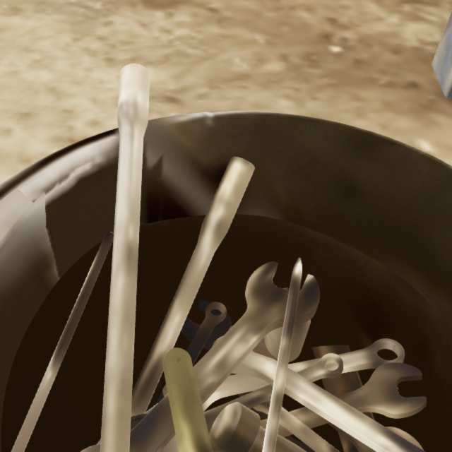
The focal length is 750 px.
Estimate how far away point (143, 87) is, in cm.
43.1
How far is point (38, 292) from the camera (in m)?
0.427
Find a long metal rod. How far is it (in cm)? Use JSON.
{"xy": [145, 385], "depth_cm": 42.5}
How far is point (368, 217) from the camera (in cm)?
46.6
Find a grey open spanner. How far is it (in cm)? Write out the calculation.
Location: (385, 385)
Edge pixels: (376, 368), (384, 415)
Apparent span = √((384 - 376)² + (415 - 368)²) = 48 px
Physical span ≈ 2.8 cm
Distance = focal length · physical span / apparent span = 750 · 2.8 / 48 = 43.8 cm
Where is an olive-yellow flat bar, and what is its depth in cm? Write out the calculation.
Location: (188, 433)
Edge pixels: (170, 404), (200, 398)
Apparent span = √((200 - 170)² + (404 - 398)²) = 31 px
Physical span ≈ 1.6 cm
Distance = focal length · physical span / apparent span = 750 · 1.6 / 31 = 38.7 cm
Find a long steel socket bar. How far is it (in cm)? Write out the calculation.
Location: (135, 104)
Edge pixels: (112, 257), (137, 258)
Apparent span = √((137 - 112)² + (258 - 257)²) = 25 px
Physical span ≈ 1.3 cm
Distance = focal length · physical span / apparent span = 750 · 1.3 / 25 = 39.0 cm
